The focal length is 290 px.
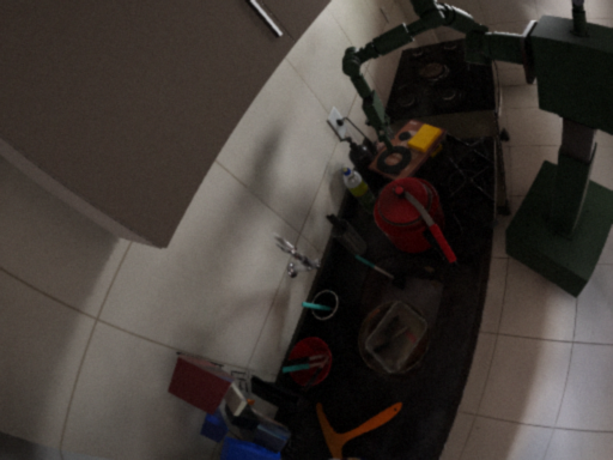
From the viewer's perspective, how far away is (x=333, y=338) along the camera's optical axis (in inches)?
37.53

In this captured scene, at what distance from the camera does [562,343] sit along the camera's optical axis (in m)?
1.067

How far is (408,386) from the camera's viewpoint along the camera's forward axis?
0.726 m

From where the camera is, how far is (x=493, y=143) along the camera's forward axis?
936 millimetres

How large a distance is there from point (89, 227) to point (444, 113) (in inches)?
55.26

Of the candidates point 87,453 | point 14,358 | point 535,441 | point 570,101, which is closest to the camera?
point 14,358

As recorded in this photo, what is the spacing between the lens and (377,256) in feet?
3.347

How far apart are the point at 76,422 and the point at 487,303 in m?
1.902

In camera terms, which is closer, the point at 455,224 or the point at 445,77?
the point at 455,224

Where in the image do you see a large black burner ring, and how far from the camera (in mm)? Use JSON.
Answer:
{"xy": [381, 164], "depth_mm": 1053}

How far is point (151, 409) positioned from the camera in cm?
57.1

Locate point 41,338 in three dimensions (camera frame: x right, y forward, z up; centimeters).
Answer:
(-53.7, 39.0, -21.9)

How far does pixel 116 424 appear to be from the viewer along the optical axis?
493 millimetres

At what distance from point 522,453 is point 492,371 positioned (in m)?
0.521

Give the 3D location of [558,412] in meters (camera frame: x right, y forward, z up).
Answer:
(1.298, 0.892, -0.941)

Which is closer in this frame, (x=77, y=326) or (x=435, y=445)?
(x=77, y=326)

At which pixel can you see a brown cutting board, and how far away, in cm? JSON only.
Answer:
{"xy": [422, 156], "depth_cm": 97.4}

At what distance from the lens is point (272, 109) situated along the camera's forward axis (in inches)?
33.71

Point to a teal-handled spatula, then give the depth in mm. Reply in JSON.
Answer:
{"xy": [396, 282], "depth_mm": 1052}

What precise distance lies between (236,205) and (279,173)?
192 mm
